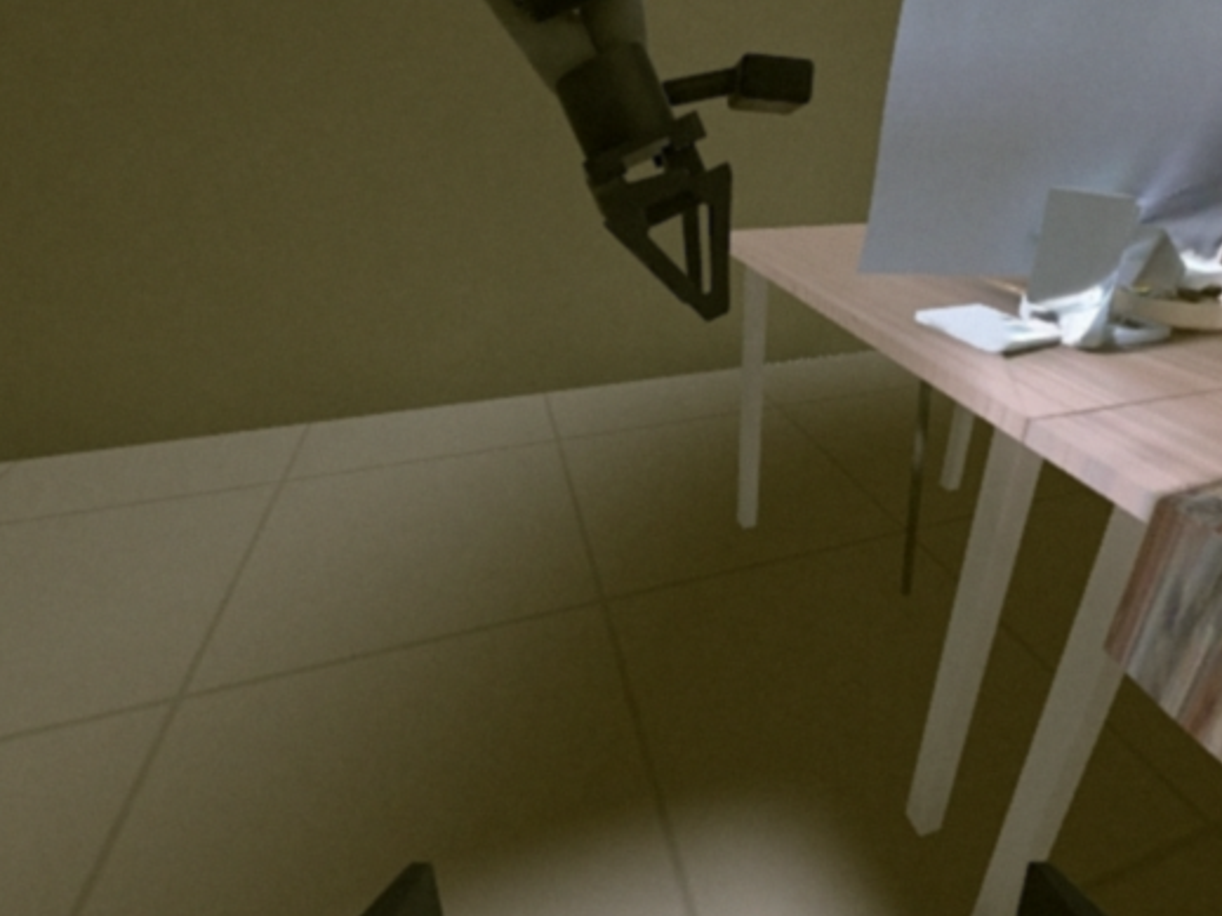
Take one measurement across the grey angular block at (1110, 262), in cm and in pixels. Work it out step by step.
Actual size ≈ 16.4 cm
Opposite edges: (1093, 345), (1124, 195)
Size in pixels = √((1124 − 1093)² + (345 − 195)²) = 153 px
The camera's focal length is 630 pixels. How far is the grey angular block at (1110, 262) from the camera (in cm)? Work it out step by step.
Depth = focal length × actual size ÷ size in pixels = 630 × 16.4 ÷ 153 = 67.5 cm
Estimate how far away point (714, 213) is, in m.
0.324
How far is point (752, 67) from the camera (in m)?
0.345
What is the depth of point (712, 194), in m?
0.318
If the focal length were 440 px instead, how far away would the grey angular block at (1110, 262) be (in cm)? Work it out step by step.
Depth = focal length × actual size ÷ size in pixels = 440 × 16.4 ÷ 153 = 47.2 cm
